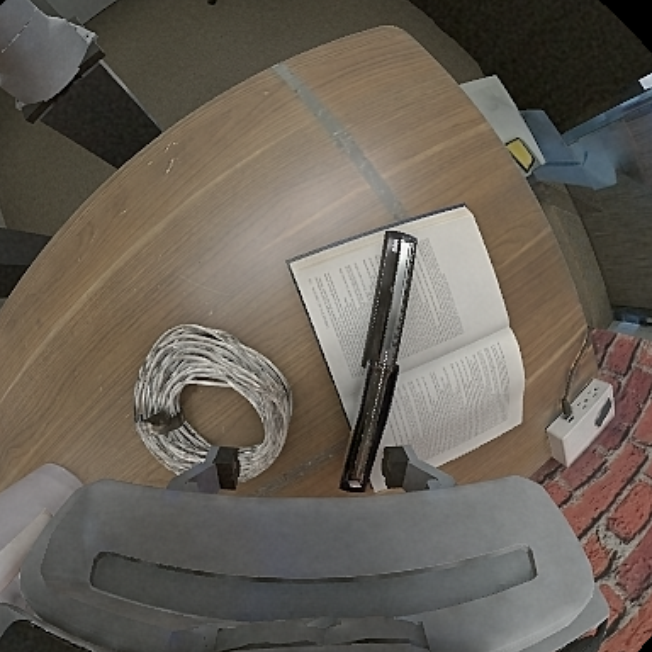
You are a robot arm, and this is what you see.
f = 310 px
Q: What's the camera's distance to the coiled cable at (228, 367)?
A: It's 30.5 cm away.
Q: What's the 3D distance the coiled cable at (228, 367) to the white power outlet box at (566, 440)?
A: I'd say 48.8 cm.
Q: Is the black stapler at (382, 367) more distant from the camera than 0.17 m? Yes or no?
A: yes
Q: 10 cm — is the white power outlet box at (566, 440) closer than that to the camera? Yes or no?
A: no
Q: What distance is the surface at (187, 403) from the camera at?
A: It's 35.1 cm away.
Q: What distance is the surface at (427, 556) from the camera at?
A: 7.6 cm, roughly.
